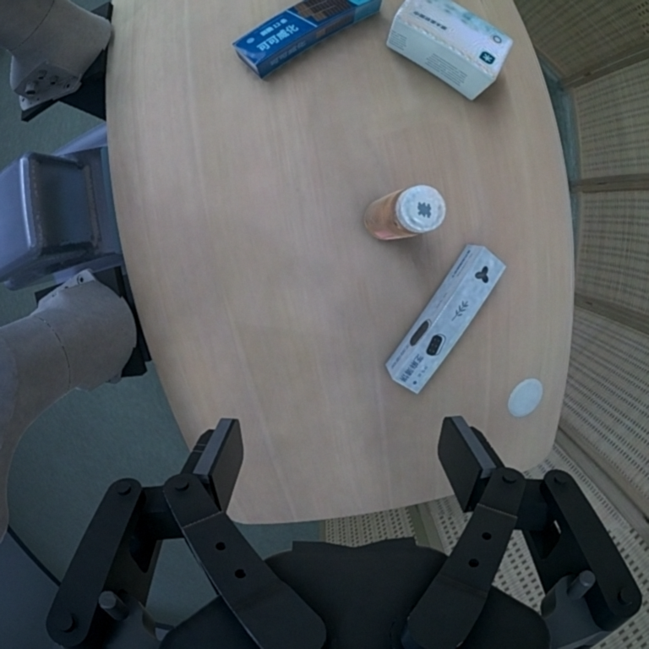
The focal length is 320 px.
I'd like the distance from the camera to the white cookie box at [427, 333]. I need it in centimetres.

38.7

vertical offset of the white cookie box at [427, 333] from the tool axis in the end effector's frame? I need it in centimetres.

down by 3.8

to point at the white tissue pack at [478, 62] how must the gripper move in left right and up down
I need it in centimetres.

right by 18.0, up by 31.2

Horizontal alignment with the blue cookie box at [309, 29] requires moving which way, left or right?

left

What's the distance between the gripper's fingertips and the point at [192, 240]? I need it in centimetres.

36.1

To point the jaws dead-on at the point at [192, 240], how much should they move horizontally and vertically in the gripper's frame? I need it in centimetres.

left by 18.7, up by 7.9

